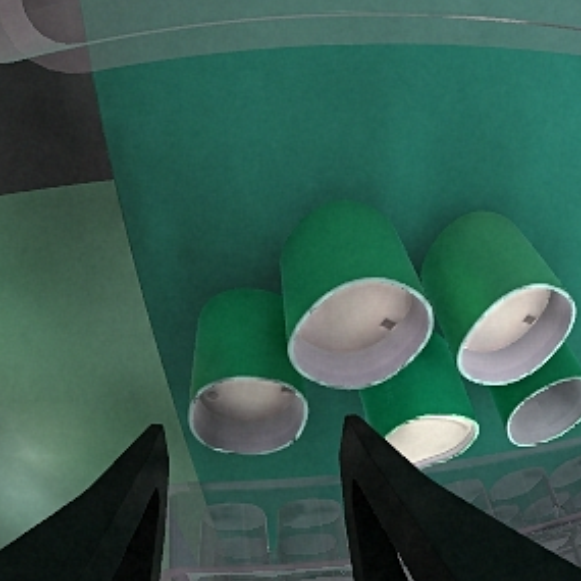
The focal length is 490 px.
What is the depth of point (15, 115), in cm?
81.5
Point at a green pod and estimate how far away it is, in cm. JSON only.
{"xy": [384, 308], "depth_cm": 10.7}
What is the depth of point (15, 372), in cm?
123.9
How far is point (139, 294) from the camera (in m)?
1.083
